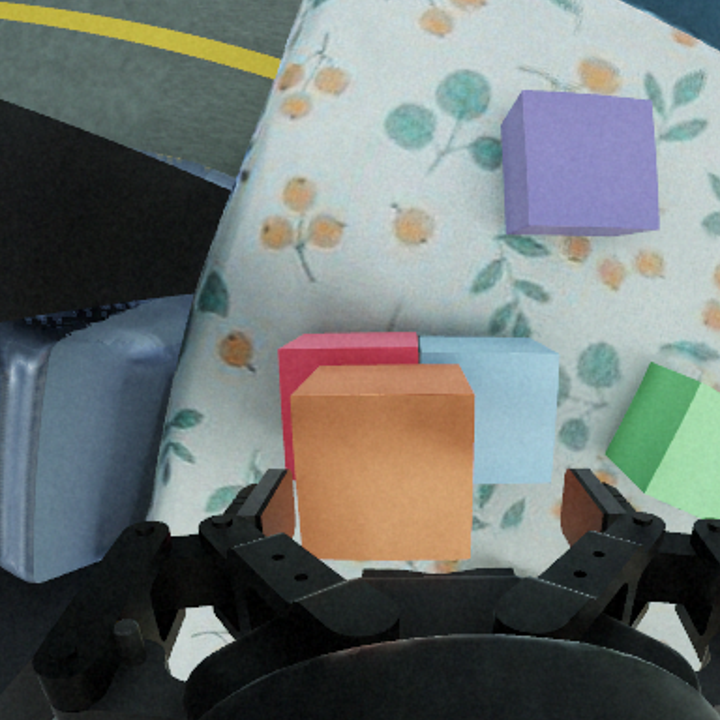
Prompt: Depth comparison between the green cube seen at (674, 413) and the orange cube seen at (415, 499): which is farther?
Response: the green cube

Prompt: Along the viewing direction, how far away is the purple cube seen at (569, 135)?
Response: 9.7 in

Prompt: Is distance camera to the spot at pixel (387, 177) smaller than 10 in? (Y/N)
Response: N

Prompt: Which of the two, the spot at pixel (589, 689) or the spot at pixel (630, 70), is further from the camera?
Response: the spot at pixel (630, 70)

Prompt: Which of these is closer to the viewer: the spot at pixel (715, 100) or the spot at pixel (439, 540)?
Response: the spot at pixel (439, 540)

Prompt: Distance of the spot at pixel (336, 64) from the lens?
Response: 12.5 in

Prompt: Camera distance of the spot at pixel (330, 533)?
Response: 8.5 in

